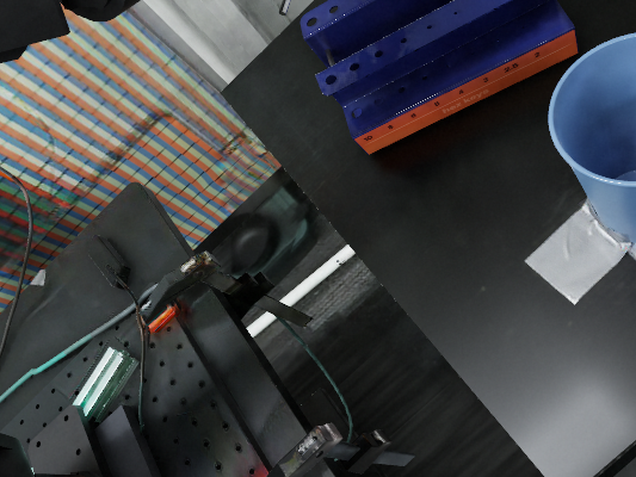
pixel x=448, y=456 z-depth	136 centimetres.
depth at pixel x=55, y=110	127 centimetres.
depth separation pixel x=606, y=318 to pixel x=144, y=32	85 centimetres.
pixel x=253, y=333 camera depth	167 centimetres.
depth order pixel x=436, y=417 vs pixel x=443, y=225 - farther	Pixel x=436, y=417.
